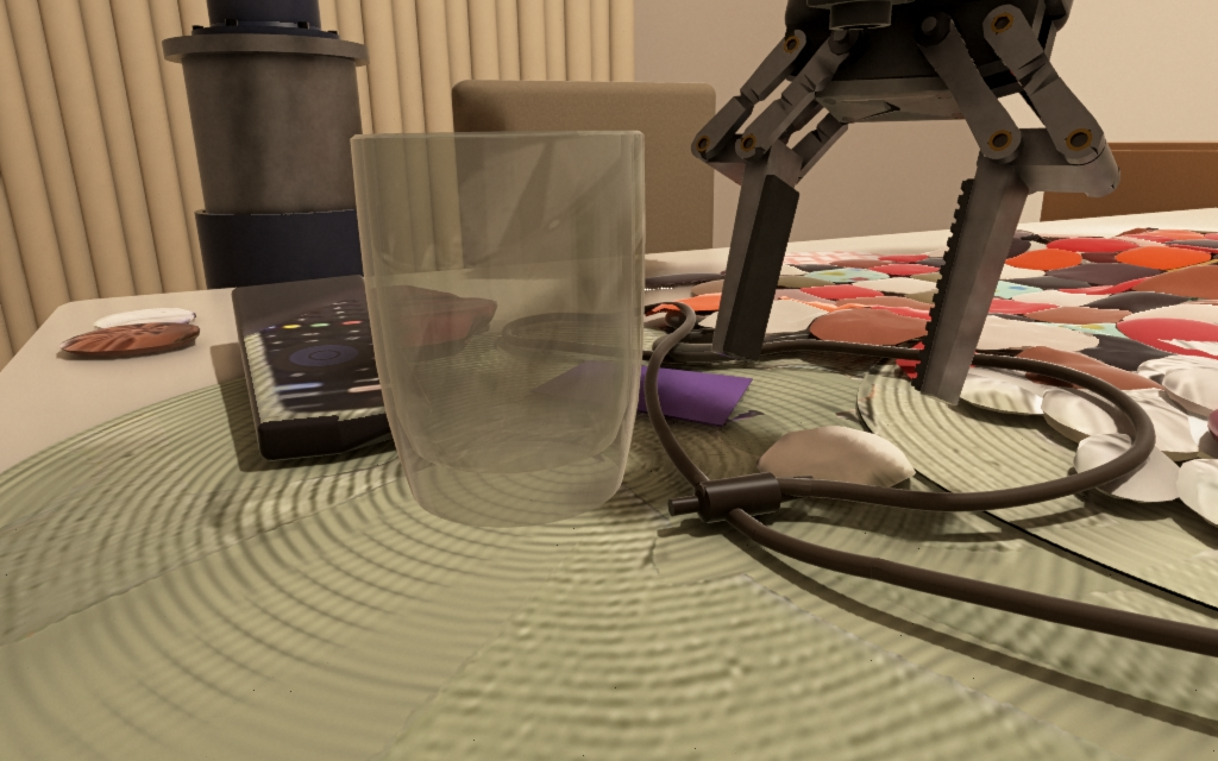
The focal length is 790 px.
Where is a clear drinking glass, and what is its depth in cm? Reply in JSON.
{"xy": [553, 230], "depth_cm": 19.8}
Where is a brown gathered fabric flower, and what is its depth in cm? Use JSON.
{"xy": [117, 339], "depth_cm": 43.1}
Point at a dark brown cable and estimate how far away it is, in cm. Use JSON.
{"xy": [723, 496], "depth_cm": 22.4}
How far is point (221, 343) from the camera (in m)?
0.460
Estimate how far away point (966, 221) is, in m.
0.224
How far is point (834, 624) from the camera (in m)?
0.183
